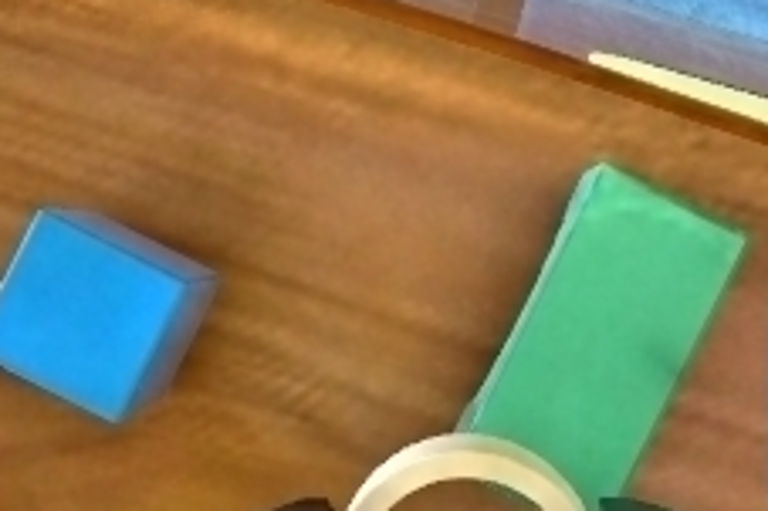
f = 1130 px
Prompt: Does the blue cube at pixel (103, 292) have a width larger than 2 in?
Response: no

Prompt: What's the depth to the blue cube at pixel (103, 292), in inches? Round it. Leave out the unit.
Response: 8

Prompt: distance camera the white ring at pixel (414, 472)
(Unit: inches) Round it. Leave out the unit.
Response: 7

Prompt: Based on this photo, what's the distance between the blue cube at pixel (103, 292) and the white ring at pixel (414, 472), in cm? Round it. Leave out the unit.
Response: 7

